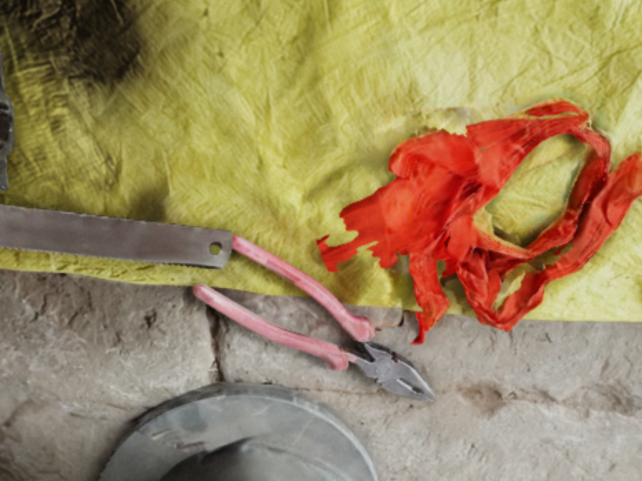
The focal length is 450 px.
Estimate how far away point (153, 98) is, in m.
0.29
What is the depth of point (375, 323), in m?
0.35
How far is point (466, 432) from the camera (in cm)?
39.3
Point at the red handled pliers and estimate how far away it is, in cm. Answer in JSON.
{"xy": [382, 363], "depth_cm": 35.4}
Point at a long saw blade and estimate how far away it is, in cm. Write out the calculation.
Pixel: (186, 247)
Opposite edges: (57, 252), (62, 211)
Span in pixels = sqrt((62 - 57)^2 + (252 - 211)^2) = 41 px
Physical span ≈ 2.9 cm
Depth = focal length * physical span / span in pixels = 450 * 2.9 / 41 = 31.8 cm
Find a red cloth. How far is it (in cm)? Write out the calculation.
Pixel: (415, 225)
Opposite edges: (413, 290), (581, 107)
Span in pixels = sqrt((581 - 413)^2 + (290 - 107)^2) = 248 px
Physical span ≈ 16.7 cm
Depth = focal length * physical span / span in pixels = 450 * 16.7 / 248 = 30.3 cm
